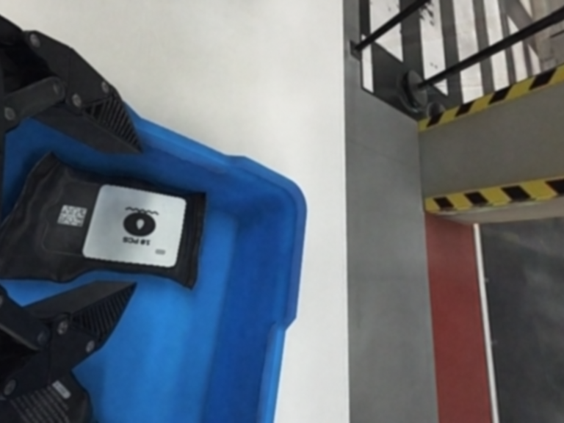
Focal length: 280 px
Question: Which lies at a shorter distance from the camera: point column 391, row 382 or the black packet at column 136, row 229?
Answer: the black packet at column 136, row 229

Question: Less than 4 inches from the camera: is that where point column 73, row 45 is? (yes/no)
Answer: no

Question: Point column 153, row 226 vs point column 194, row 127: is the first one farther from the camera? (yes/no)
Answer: no

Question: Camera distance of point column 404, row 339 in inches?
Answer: 70.8 inches or so.

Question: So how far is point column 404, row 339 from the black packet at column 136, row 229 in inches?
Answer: Roughly 77.6 inches.

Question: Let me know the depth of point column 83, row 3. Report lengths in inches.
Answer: Somewhere near 8.9 inches.

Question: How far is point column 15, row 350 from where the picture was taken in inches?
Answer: Roughly 3.4 inches.

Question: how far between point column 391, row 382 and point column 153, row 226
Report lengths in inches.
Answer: About 74.4 inches, straight-line.

